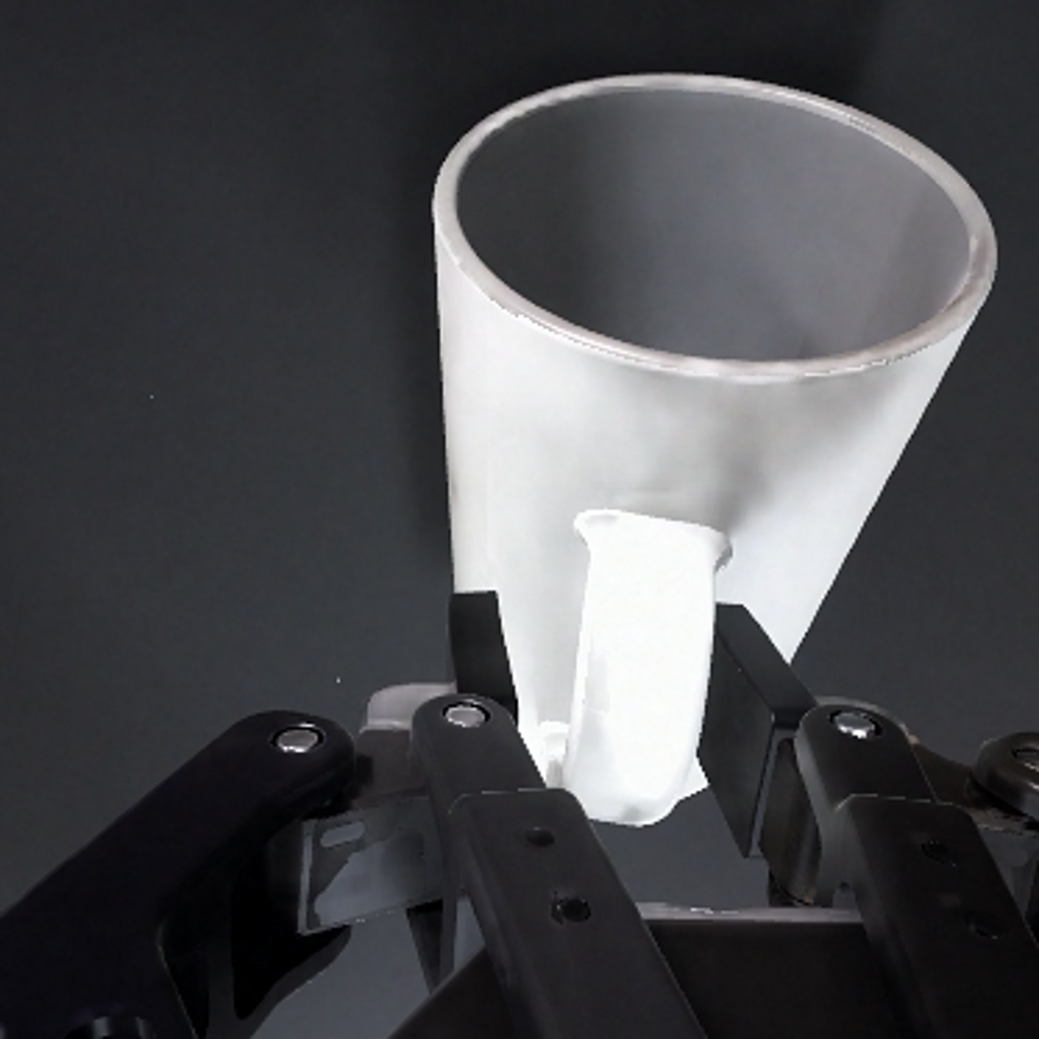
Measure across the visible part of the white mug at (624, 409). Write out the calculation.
Physical size ≈ 7.6 cm
Edge pixels: (437, 308), (857, 534)
Apparent size = √((857 - 437)² + (534 - 308)²) = 477 px
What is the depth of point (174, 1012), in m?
0.081
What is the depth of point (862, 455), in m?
0.161
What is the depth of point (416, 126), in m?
0.204
